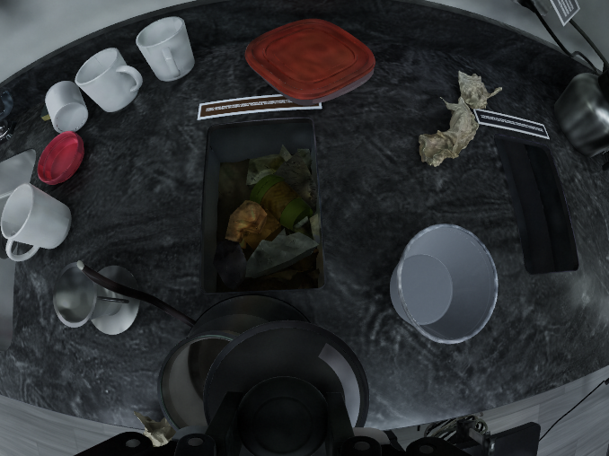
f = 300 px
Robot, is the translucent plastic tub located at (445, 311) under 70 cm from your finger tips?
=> yep
